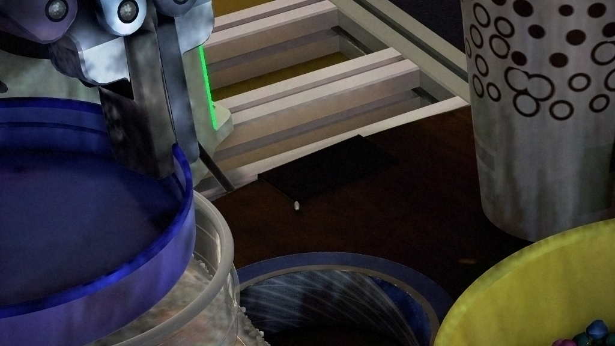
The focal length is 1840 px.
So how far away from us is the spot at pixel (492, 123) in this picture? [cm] 68.0 cm.
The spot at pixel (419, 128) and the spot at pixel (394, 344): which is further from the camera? The spot at pixel (419, 128).
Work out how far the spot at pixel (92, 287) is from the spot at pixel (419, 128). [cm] 40.5 cm.
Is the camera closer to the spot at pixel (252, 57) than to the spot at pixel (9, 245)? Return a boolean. False
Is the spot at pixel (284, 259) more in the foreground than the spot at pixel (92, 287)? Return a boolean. False
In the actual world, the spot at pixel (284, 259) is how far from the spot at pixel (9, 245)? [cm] 23.3 cm.
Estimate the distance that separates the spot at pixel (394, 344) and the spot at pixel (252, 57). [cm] 70.7 cm.
